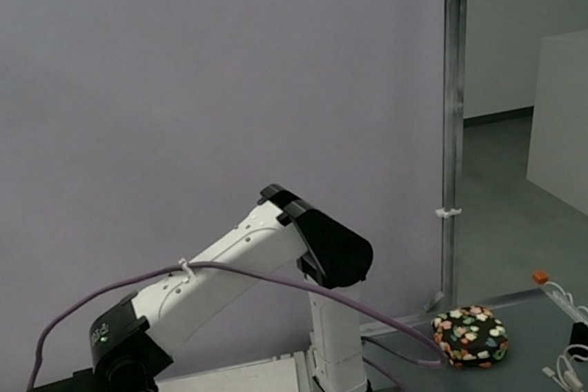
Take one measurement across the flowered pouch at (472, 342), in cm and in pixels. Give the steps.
Real size ≈ 12.6 cm
Edges: (460, 307), (481, 367)
Size in the image = √((481 − 460)² + (367 − 307)²) = 64 px
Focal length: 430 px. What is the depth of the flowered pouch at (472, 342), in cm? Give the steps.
Distance = focal length × real size ÷ size in the image = 430 × 12.6 ÷ 64 = 84.7 cm
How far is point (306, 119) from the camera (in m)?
0.75
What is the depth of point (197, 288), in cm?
42.7
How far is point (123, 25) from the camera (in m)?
0.65
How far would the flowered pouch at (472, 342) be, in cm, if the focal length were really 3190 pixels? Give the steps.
Distance = focal length × real size ÷ size in the image = 3190 × 12.6 ÷ 64 = 628.0 cm
